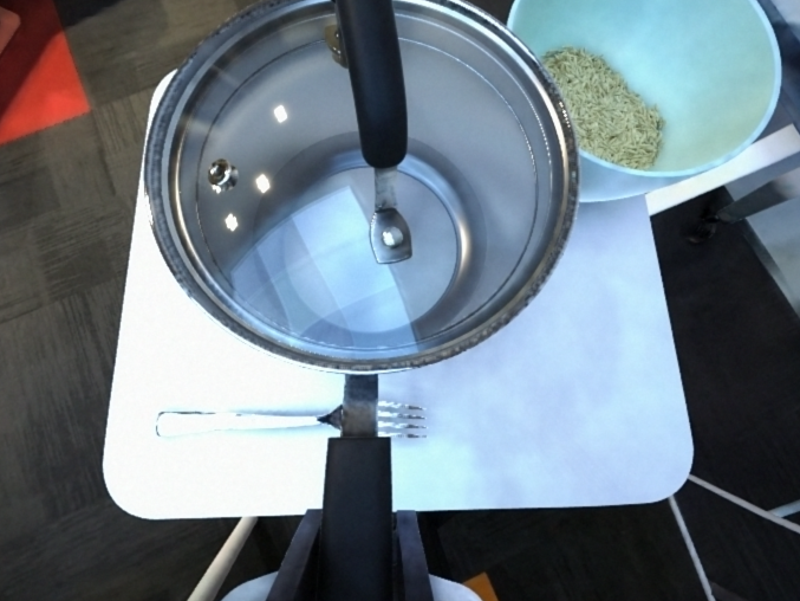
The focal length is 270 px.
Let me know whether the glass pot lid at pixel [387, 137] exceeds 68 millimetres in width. yep
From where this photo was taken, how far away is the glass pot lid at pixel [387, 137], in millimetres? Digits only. 63
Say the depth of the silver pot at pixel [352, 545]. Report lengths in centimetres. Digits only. 7.8
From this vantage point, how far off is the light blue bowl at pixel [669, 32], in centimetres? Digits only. 17.8
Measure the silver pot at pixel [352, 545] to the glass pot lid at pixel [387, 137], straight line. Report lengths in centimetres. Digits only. 11.0
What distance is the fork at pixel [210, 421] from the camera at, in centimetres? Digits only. 18.9
